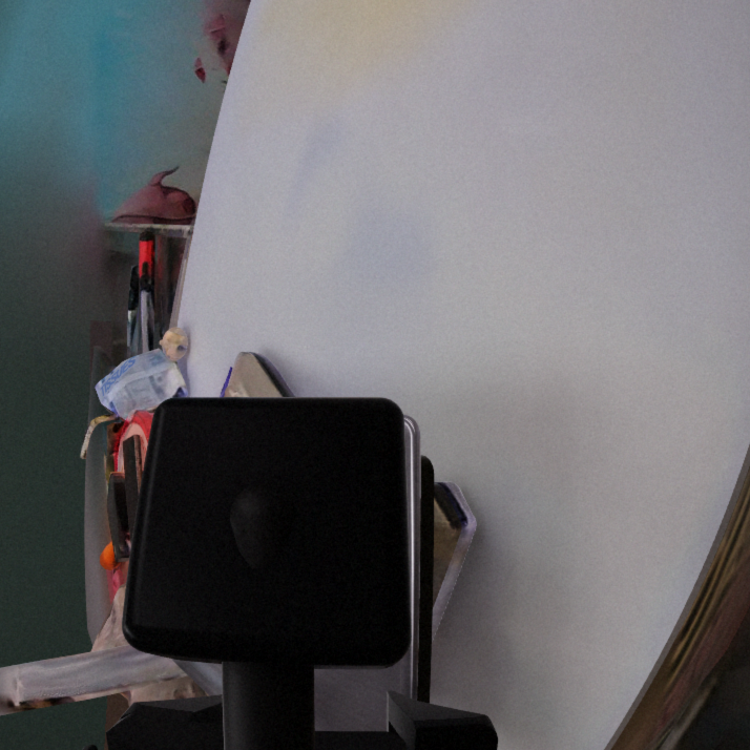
Vertically, in the tool's frame, how far is it from the tool tip's line to the surface at 383,711, in inches?
down 2.2 inches
Vertically, in the tool's frame, how far is it from the tool tip's line to the surface at 434,582, in inches?
up 0.2 inches
Vertically, in the tool's frame, how far is it from the tool tip's line to the surface at 416,628, in inches?
up 0.5 inches
